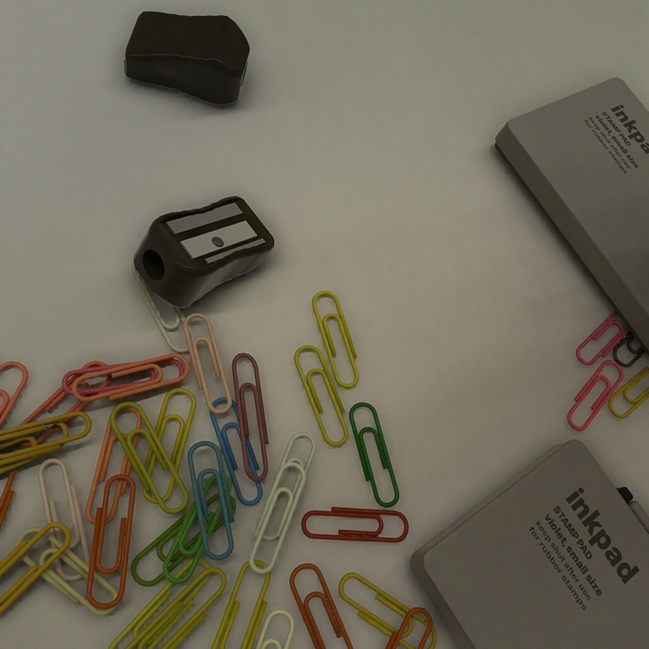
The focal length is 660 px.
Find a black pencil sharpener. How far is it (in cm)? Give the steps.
Pixel: (197, 248)
Opposite edges: (180, 211), (221, 283)
Apparent size = sqrt((221 - 180)^2 + (283 - 211)^2) = 83 px
Actual size: about 2.3 cm
Distance = focal length * actual size / apparent size = 660 * 2.3 / 83 = 18.3 cm
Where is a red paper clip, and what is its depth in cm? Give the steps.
Pixel: (353, 535)
Opposite edges: (301, 521), (408, 527)
Apparent size = sqrt((408 - 301)^2 + (527 - 521)^2) = 107 px
Actual size: about 2.8 cm
Distance = focal length * actual size / apparent size = 660 * 2.8 / 107 = 17.3 cm
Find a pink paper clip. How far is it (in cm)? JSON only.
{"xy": [585, 393], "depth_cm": 19.9}
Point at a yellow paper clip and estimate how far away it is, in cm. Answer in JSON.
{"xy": [386, 630], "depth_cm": 16.1}
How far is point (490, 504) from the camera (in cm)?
16.8
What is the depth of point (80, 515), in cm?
15.4
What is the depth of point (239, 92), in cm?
20.5
